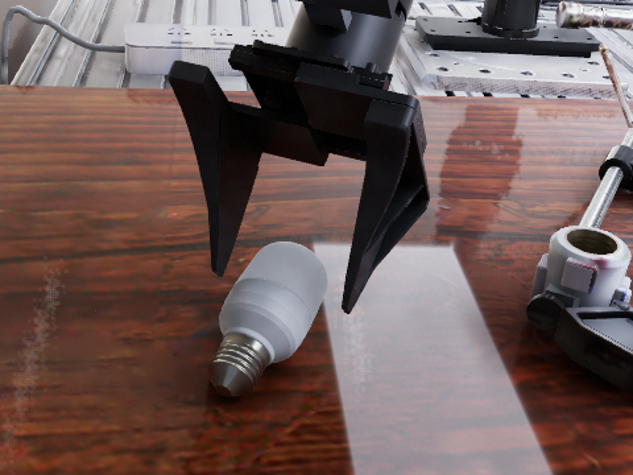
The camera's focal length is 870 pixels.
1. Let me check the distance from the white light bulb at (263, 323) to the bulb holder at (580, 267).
I'd say 18.3 centimetres.
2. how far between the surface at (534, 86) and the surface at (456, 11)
Roughly 30.8 centimetres.
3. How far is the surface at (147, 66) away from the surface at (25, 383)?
Somewhere around 46.3 centimetres.
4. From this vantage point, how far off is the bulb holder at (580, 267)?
It's 48.8 centimetres away.
